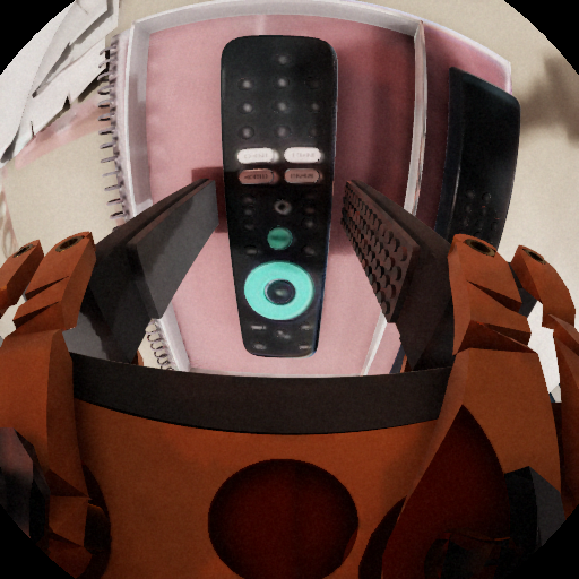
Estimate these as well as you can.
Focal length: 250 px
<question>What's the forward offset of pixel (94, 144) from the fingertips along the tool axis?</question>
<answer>24 mm.</answer>
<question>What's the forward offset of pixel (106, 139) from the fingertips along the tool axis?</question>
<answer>24 mm.</answer>
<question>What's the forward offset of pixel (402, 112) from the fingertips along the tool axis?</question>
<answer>12 mm.</answer>
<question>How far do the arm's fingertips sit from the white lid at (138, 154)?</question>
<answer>73 mm.</answer>
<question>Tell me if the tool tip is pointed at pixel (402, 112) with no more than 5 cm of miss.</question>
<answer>No.</answer>
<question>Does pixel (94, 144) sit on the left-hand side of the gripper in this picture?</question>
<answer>Yes.</answer>
